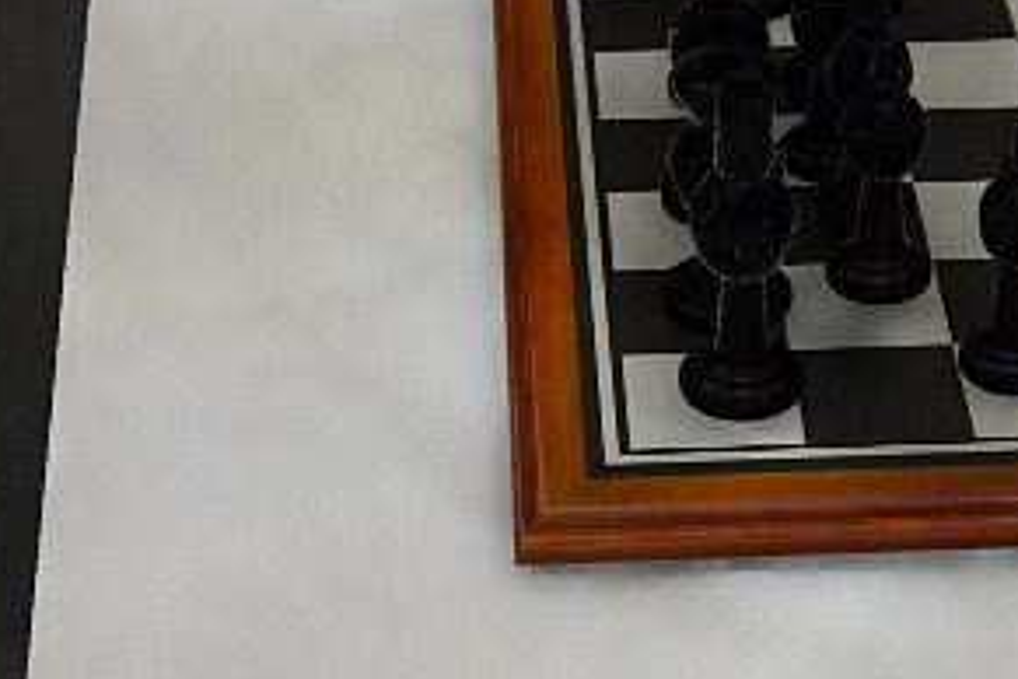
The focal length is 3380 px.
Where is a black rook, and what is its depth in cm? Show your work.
Pixel: (753, 372)
Edges: (741, 77), (741, 423)
Span in the image = 423 - 77 = 346 px
True span ~ 8.3 cm
Distance = focal length * true span / span in the image = 3380 * 8.3 / 346 = 81.1 cm
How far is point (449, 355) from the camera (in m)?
0.844
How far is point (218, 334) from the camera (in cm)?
85.3
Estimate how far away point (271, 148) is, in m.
0.933
